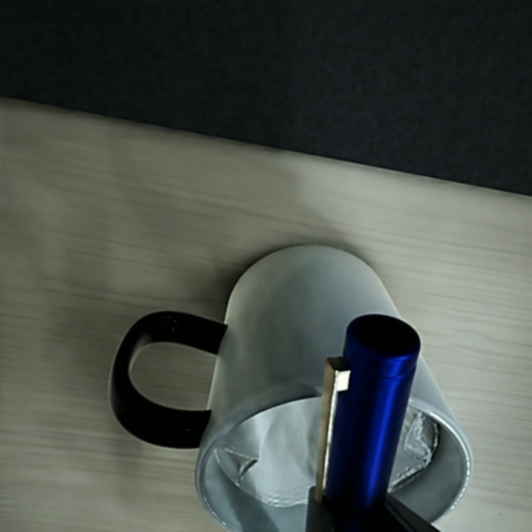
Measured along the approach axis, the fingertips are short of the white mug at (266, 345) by 33 mm.
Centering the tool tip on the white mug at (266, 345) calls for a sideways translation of 19 mm left.
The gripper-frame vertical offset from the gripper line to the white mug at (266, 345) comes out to 23 mm up.
